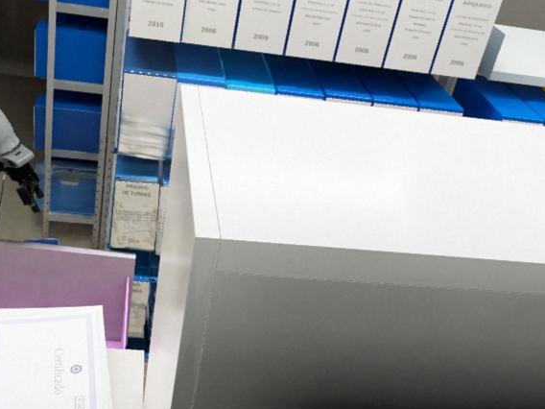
Checking the spot at (152, 366) against the spot at (301, 114), the one with less depth is the spot at (301, 114).
As for the spot at (414, 73) and the spot at (189, 223), the farther away is the spot at (414, 73).
The spot at (233, 125) sits 90 centimeters from the camera.
The closed file box at (133, 182) and the spot at (189, 223) are 131 centimeters apart.
In camera coordinates, the spot at (390, 172) has a depth of 87 centimeters.
Relative to the camera, the spot at (433, 43) sits at a depth of 193 centimeters.
Relative to the camera, the closed file box at (133, 182) sits at a depth of 200 centimeters.
The 3D distance between the spot at (414, 73) and the spot at (390, 172) comes to 146 centimeters.
